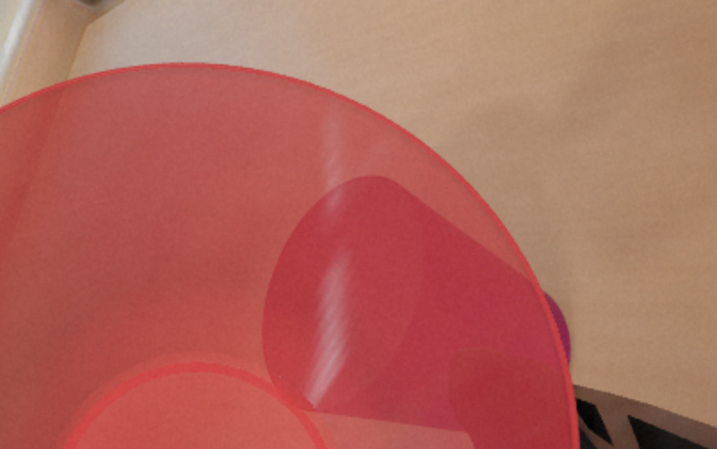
depth reading for the spot at pixel x=625, y=339 = 0.294 m
depth reading for the spot at pixel x=571, y=236 = 0.324 m
the spot at pixel x=365, y=57 distance from viewpoint = 0.469 m
depth at the spot at pixel x=442, y=125 = 0.400 m
